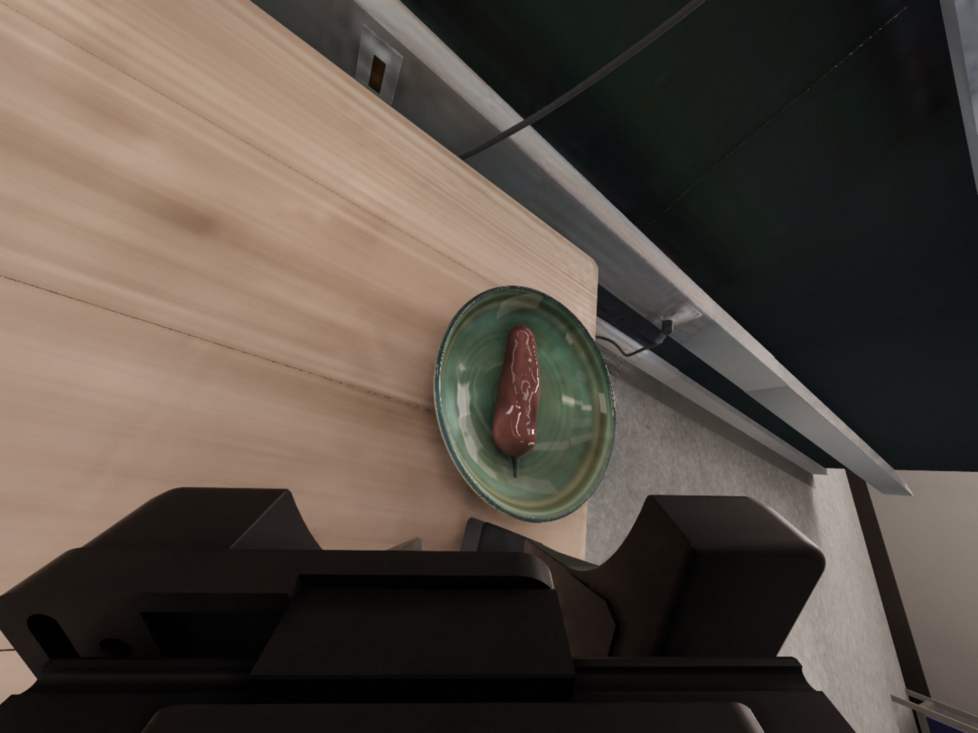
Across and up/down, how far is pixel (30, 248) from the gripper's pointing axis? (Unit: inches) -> 9.3 inches left / 5.4 inches up
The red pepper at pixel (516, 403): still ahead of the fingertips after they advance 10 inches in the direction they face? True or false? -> false
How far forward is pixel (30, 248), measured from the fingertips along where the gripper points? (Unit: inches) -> 2.6 inches
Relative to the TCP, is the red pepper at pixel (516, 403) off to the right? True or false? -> true
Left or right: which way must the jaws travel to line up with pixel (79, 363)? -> left
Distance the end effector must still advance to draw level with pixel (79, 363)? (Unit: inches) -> 1.8 inches
